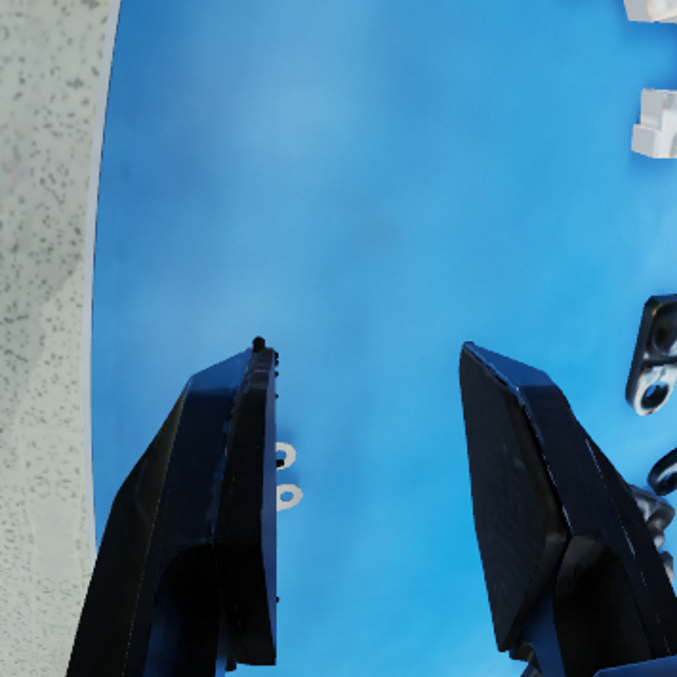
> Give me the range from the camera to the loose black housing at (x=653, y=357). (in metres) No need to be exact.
0.18
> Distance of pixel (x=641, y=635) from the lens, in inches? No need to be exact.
2
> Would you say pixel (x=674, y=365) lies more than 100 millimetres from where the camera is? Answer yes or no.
Yes.
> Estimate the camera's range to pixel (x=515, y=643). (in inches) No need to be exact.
3
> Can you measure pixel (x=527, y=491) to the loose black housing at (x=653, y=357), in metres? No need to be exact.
0.14
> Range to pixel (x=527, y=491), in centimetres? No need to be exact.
7
